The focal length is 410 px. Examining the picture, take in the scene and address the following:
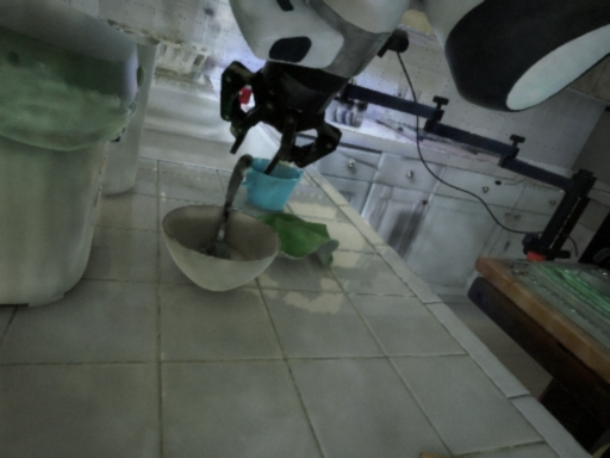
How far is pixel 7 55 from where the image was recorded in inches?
9.07

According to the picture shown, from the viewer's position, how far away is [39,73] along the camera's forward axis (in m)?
0.240

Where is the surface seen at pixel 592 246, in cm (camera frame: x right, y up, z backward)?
(66.5, -4.0, -94.3)

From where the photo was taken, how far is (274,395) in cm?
33.4

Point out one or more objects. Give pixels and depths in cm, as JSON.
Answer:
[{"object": "grey bowl", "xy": [259, 245], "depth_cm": 48.3}, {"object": "drawer", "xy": [388, 167], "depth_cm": 188.8}, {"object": "green cloth", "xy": [300, 245], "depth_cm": 53.2}, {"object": "metal utensil", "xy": [216, 246], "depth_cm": 47.3}]

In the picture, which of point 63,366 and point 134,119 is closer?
point 63,366

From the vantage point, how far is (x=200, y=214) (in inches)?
18.95

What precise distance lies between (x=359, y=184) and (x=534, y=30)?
163.4 cm

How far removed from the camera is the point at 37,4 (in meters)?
0.287

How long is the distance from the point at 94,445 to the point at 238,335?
15.1 cm

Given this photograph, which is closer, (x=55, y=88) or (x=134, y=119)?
(x=55, y=88)

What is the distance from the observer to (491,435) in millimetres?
362

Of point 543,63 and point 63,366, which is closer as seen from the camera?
point 543,63

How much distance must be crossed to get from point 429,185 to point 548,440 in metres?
1.729

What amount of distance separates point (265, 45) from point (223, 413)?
0.271 metres

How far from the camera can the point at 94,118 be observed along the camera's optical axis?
267 millimetres

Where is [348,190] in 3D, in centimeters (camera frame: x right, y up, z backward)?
(20.0, 17.8, -187.8)

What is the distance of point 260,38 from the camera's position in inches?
11.39
